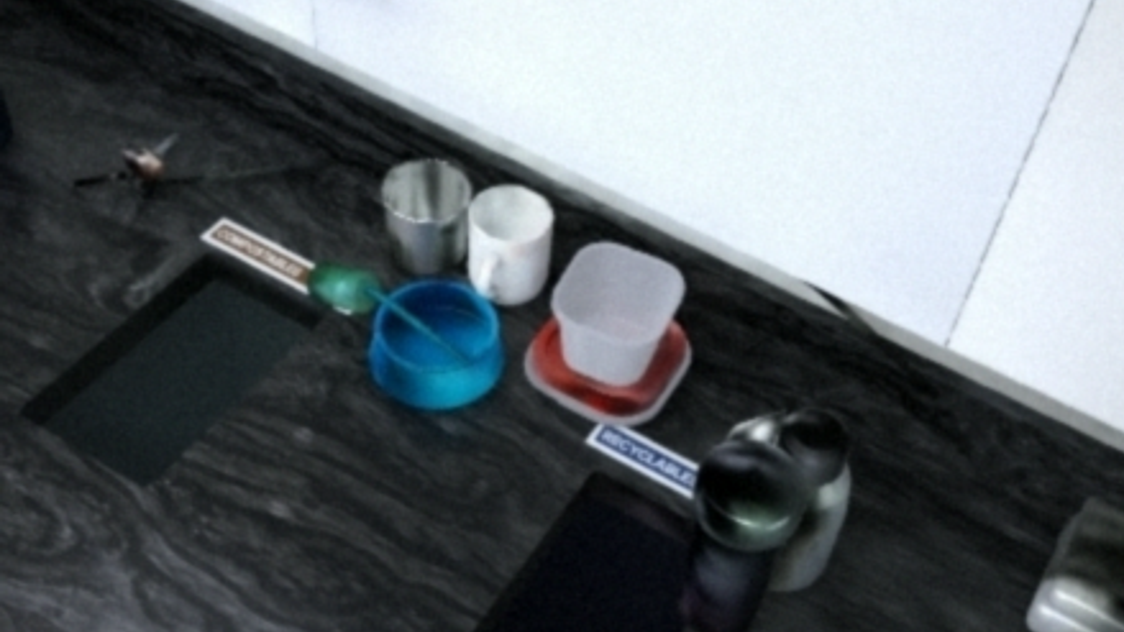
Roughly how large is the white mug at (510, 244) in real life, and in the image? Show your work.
Physical size ≈ 11.5 cm
Endpoints: (510, 184), (510, 303)
Size in pixels = 303 - 184 = 119 px
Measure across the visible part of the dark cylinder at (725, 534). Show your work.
Physical size ≈ 7.0 cm
Endpoints: (693, 519), (777, 558)
Size in pixels = √((777 - 693)² + (558 - 519)²) = 93 px
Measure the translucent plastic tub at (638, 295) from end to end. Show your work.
Physical size ≈ 11.9 cm
Endpoints: (578, 370), (639, 252)
Size in pixels = √((639 - 578)² + (370 - 252)²) = 133 px
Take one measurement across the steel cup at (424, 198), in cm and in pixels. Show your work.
Physical size ≈ 11.4 cm
Endpoints: (414, 272), (431, 158)
Size in pixels = √((431 - 414)² + (272 - 158)²) = 115 px
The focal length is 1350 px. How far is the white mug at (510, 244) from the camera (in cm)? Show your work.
Depth = focal length · physical size / size in pixels = 1350 · 11.5 / 119 = 130.5 cm
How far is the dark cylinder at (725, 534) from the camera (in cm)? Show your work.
Depth = focal length · physical size / size in pixels = 1350 · 7.0 / 93 = 101.6 cm
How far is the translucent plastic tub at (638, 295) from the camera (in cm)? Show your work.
Depth = focal length · physical size / size in pixels = 1350 · 11.9 / 133 = 120.8 cm
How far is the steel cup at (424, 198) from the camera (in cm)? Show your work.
Depth = focal length · physical size / size in pixels = 1350 · 11.4 / 115 = 133.8 cm
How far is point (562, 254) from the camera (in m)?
1.341
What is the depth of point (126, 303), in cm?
126.7
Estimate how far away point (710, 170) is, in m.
0.729
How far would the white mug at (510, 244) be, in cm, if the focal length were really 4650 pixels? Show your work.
Depth = focal length · physical size / size in pixels = 4650 · 11.5 / 119 = 449.4 cm
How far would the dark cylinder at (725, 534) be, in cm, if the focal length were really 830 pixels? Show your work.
Depth = focal length · physical size / size in pixels = 830 · 7.0 / 93 = 62.5 cm
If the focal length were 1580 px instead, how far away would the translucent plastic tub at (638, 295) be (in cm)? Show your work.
Depth = focal length · physical size / size in pixels = 1580 · 11.9 / 133 = 141.4 cm
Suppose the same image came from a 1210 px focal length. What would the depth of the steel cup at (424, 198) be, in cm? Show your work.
Depth = focal length · physical size / size in pixels = 1210 · 11.4 / 115 = 119.9 cm
